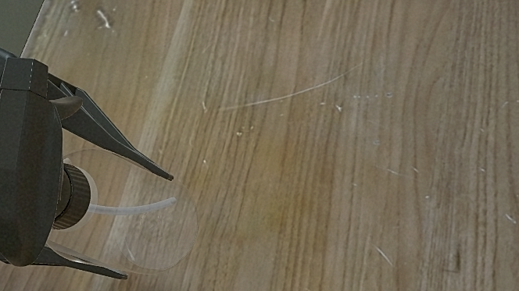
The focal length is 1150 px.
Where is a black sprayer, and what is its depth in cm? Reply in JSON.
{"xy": [24, 149], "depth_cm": 50.8}
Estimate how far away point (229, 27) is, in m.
0.86
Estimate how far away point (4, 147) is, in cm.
50.8
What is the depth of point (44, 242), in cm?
52.5
